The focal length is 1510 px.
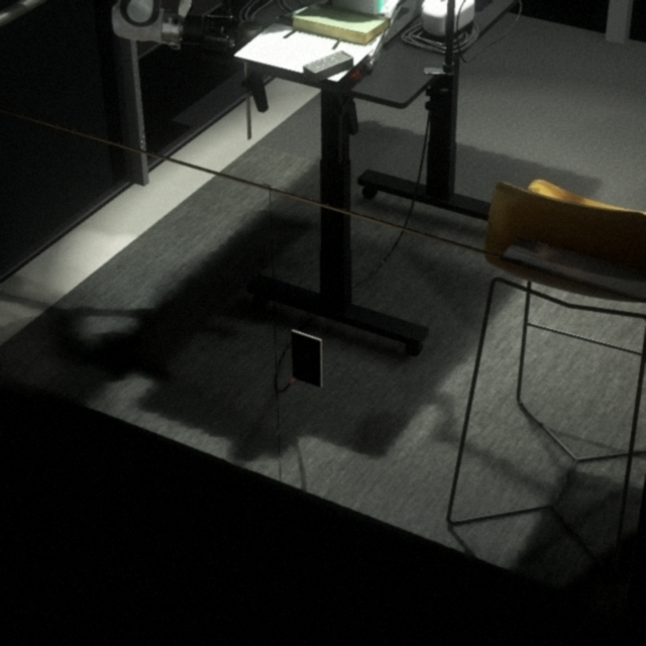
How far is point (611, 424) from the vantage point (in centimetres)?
413.7

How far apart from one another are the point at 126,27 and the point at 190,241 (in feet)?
3.756

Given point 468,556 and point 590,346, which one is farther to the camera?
point 590,346

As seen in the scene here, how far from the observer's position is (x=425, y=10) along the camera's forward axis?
3957mm

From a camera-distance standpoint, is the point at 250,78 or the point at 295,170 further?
the point at 295,170

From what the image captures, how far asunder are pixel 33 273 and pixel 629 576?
2139 mm

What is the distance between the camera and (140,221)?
5011mm

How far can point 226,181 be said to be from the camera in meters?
5.226

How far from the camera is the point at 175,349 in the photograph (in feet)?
14.554

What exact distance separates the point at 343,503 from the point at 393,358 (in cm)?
63.3

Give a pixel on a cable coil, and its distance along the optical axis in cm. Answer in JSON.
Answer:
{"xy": [417, 43], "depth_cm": 395.1}

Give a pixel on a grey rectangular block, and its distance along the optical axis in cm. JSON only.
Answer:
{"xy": [321, 68], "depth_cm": 369.6}

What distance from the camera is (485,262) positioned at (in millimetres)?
4793

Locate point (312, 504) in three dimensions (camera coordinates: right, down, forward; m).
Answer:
(-0.027, 0.468, 3.889)

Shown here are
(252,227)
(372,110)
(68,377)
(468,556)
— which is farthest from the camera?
(372,110)

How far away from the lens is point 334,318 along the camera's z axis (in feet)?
14.567

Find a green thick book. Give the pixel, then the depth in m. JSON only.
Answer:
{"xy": [340, 26], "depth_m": 3.850}

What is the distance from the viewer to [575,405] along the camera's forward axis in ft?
13.800

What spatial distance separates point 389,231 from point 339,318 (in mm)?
617

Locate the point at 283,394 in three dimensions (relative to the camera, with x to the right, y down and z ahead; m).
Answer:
(-0.113, 0.201, 4.260)
